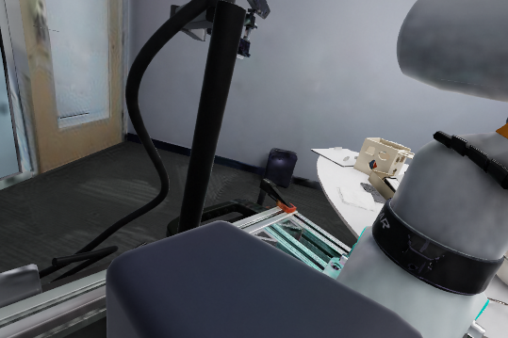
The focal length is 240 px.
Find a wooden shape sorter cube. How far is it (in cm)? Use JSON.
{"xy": [376, 145], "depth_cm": 97.6}
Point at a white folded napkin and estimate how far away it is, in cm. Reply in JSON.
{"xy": [353, 200], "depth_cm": 73.6}
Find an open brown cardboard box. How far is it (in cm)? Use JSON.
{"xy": [372, 178], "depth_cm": 91.7}
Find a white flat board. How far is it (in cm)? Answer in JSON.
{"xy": [325, 153], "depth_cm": 115.4}
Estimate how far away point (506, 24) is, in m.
0.188
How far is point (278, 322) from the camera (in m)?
0.119
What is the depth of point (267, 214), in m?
0.482
